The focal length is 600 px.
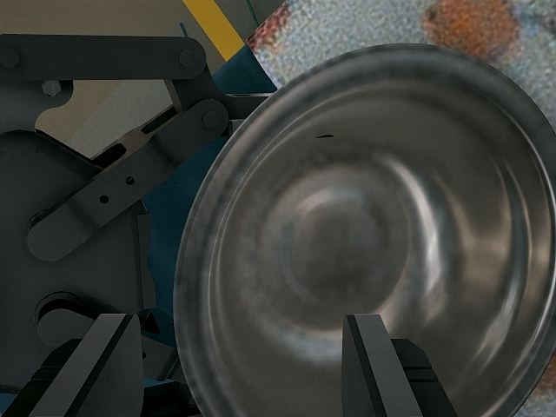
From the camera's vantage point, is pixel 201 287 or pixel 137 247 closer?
pixel 201 287

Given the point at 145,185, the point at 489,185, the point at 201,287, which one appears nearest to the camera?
the point at 201,287

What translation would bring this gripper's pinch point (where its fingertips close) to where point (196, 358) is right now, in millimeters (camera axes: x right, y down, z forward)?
(-13, 7, 35)

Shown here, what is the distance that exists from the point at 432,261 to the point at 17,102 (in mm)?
150

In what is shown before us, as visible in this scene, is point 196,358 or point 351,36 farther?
point 351,36

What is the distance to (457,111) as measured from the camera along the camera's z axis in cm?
18.2

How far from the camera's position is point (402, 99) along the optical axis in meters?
0.177

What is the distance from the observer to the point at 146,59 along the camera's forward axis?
171 mm

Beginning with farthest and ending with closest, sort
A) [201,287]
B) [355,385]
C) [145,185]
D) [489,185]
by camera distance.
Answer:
[489,185]
[145,185]
[201,287]
[355,385]

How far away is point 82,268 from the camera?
7.05 inches

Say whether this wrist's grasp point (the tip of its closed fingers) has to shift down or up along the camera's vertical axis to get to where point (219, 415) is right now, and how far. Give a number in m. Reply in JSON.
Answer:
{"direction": "down", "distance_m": 0.023}

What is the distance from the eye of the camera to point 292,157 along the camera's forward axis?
0.648 feet

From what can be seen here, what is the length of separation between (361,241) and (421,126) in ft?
0.151

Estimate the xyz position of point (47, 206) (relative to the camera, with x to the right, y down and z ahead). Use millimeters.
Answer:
(-66, -1, 171)

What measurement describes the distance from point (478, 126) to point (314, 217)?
0.199 ft

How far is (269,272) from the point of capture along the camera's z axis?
0.204m

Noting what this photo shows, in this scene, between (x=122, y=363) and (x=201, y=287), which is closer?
(x=122, y=363)

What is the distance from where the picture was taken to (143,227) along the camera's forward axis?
184 millimetres

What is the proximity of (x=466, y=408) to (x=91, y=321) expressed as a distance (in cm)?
12.2

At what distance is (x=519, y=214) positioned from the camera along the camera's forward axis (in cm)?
19.8

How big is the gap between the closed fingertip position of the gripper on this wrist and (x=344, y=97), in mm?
84

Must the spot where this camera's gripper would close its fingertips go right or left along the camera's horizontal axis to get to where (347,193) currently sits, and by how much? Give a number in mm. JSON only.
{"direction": "right", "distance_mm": 32}

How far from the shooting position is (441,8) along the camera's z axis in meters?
0.203

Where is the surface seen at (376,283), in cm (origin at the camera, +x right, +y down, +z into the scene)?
(3.6, 2.8, 22.0)

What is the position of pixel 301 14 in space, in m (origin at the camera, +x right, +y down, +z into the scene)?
(0.009, -0.071, 0.220)

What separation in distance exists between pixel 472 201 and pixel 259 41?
0.099 metres

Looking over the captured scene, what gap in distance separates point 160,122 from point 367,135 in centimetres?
6.9
